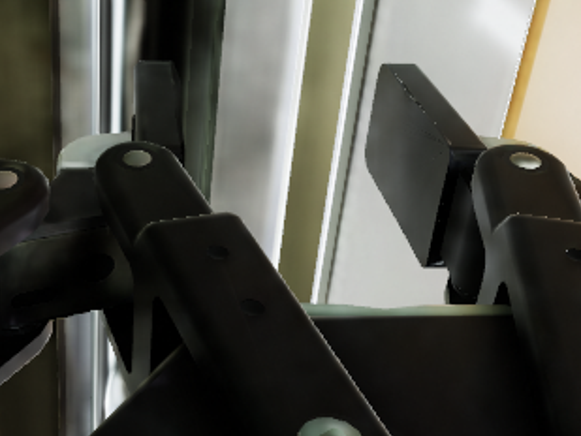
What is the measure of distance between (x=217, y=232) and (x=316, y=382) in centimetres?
2.4

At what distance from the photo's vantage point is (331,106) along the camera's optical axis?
19.0 cm

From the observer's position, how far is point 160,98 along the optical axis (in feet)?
0.46

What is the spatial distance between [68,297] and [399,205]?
0.212ft

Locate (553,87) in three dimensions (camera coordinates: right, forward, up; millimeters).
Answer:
(57, 204, 30)

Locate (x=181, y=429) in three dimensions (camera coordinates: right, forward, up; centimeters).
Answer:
(-1.0, 7.9, -1.9)

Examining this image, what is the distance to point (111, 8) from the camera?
17.5 centimetres

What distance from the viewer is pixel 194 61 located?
0.19 metres

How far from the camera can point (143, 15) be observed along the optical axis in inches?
7.15

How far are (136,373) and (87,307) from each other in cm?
1.6

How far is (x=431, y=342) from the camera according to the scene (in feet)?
0.31

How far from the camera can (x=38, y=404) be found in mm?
223

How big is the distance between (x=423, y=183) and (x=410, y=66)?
2.8 centimetres

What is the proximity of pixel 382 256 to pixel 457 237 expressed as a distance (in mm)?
87

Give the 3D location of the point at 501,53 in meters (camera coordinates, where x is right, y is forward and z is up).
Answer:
(0.045, 0.198, 0.036)

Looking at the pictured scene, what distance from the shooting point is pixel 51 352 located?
214 mm

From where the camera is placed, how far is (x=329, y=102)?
0.19 metres
